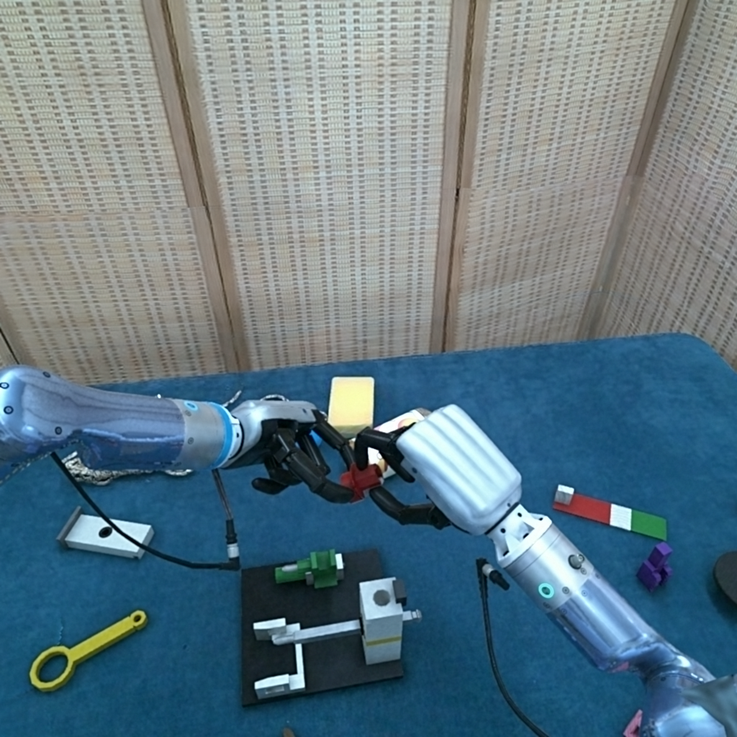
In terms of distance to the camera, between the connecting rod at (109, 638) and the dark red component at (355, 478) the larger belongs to the connecting rod.
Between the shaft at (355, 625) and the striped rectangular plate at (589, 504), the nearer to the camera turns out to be the shaft.
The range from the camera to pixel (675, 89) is 121.4 centimeters.
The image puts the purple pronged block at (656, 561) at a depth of 69.9 centimeters.
